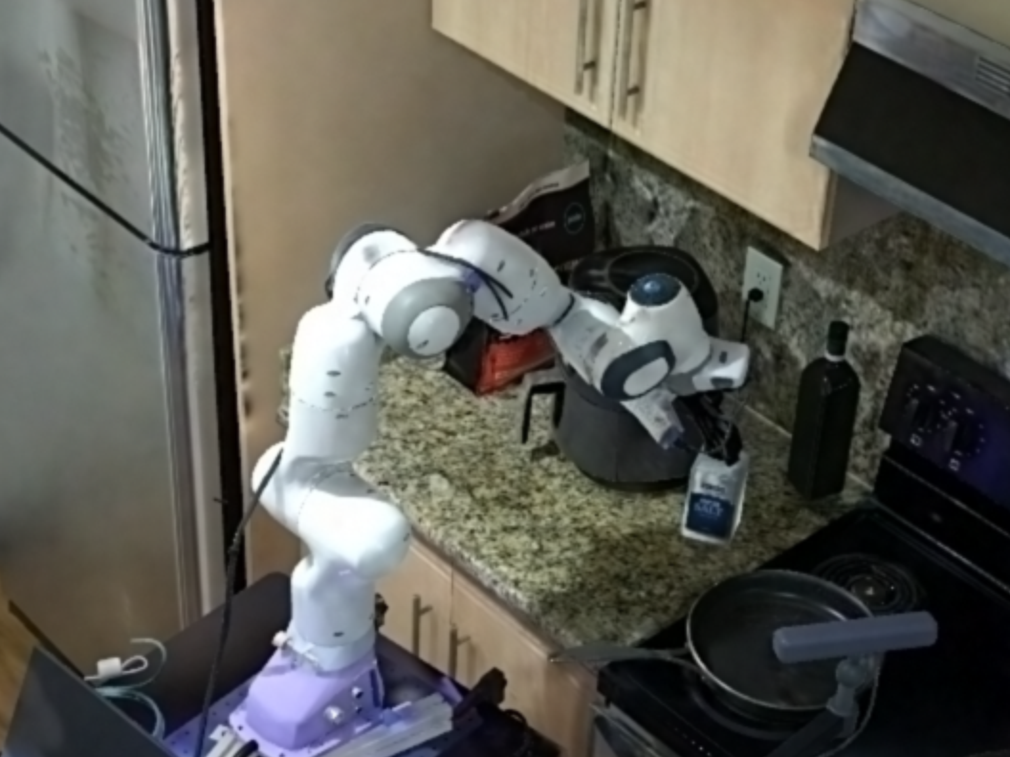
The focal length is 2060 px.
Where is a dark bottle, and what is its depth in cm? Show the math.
Position in the image: (821, 379)
Opposite edges: (796, 414), (854, 423)
Size in pixels = √((854 − 796)² + (423 − 414)²) = 59 px
True size ≈ 9.2 cm
Depth = focal length × true size ÷ size in pixels = 2060 × 9.2 ÷ 59 = 321.2 cm
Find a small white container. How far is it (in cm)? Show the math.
Position in the image: (708, 492)
Opposite edges: (686, 491), (742, 500)
Size in pixels = √((742 − 686)² + (500 − 491)²) = 57 px
True size ≈ 8.4 cm
Depth = focal length × true size ÷ size in pixels = 2060 × 8.4 ÷ 57 = 303.6 cm
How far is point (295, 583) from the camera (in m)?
2.72
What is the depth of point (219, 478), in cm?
335.6
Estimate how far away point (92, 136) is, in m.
3.10
